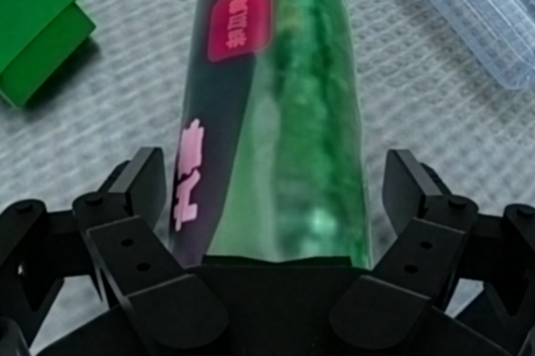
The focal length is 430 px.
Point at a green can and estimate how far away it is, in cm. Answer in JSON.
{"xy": [257, 149], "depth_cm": 11.4}
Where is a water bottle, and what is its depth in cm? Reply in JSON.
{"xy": [485, 12], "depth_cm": 17.5}
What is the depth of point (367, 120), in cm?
19.2
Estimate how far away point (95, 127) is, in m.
0.185
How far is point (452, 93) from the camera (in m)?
0.201
